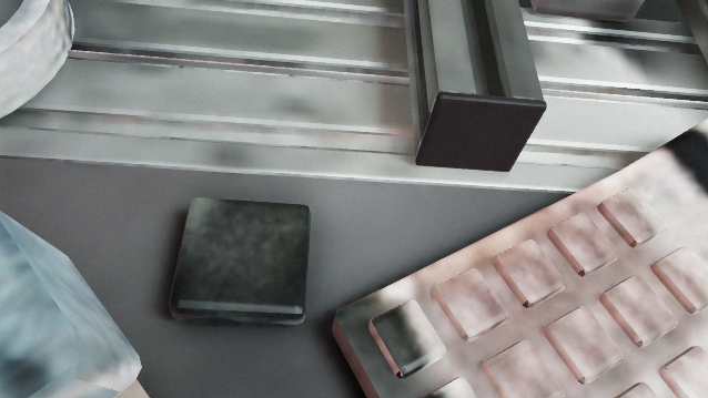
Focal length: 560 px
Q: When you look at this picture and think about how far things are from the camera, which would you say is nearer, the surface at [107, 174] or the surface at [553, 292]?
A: the surface at [553, 292]
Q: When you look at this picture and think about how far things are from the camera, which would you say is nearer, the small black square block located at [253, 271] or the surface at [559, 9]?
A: the small black square block located at [253, 271]
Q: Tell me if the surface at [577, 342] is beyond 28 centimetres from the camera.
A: no
